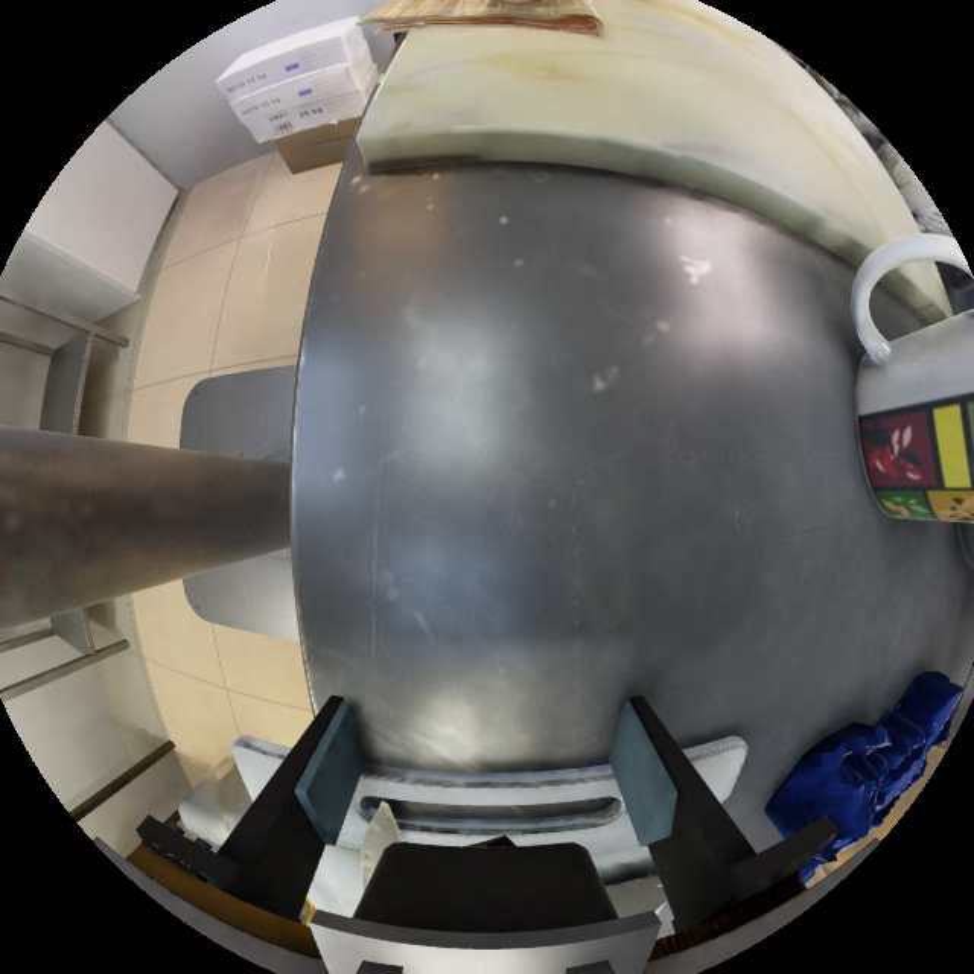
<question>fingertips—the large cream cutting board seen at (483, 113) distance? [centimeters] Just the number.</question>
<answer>21.1</answer>
